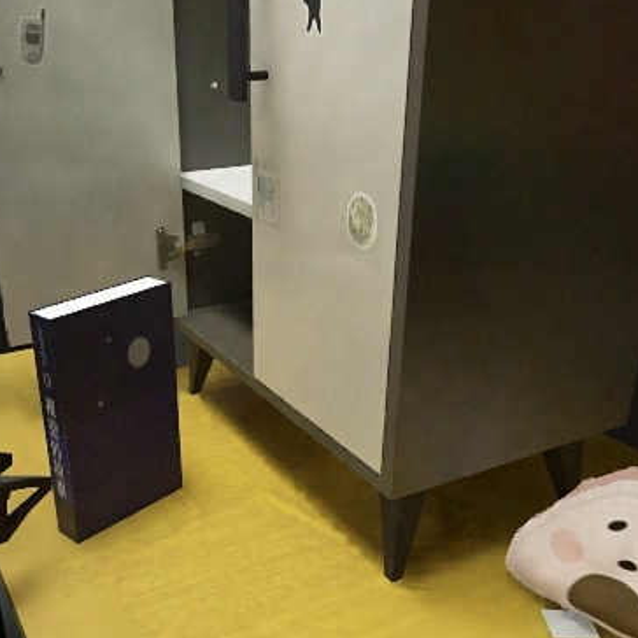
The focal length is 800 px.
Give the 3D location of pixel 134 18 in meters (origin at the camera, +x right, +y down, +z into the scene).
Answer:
(-0.229, -0.367, 0.993)

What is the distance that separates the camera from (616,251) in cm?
80.5

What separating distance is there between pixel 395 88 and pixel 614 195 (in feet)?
0.832

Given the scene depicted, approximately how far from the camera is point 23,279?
3.328 ft

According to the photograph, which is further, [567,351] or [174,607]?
[567,351]

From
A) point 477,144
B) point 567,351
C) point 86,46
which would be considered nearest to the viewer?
point 477,144

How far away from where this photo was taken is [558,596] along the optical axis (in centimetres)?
77.2

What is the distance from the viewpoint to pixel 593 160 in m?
0.748

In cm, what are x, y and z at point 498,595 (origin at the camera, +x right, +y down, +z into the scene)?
(17.9, 27.9, 80.8)

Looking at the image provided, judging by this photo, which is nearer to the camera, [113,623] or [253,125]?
[113,623]

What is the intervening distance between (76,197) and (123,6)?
236 mm

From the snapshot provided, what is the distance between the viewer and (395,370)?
71.2cm

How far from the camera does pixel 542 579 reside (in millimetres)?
779

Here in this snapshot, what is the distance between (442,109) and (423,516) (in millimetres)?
487

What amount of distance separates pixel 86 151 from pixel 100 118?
0.045 meters

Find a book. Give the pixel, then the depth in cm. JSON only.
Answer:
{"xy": [81, 377], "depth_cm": 80.4}

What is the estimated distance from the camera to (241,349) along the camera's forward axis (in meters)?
1.046

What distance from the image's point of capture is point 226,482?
984 millimetres
